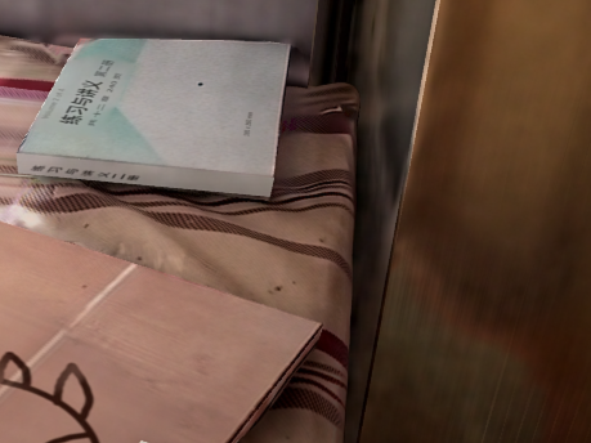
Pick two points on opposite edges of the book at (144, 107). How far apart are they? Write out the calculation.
Physical span ≈ 14.7 cm
Edge pixels: (46, 98), (281, 120)
Apparent span = √((281 − 46)² + (120 − 98)²) = 236 px
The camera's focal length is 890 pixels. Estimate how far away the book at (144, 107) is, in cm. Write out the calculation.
Distance from the camera = focal length × physical span / apparent span = 890 × 14.7 / 236 = 55.4 cm
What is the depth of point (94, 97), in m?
0.56
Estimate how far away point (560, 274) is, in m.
0.57
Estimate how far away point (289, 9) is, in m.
0.62
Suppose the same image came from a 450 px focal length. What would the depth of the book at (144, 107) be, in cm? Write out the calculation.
Distance from the camera = focal length × physical span / apparent span = 450 × 14.7 / 236 = 28.0 cm
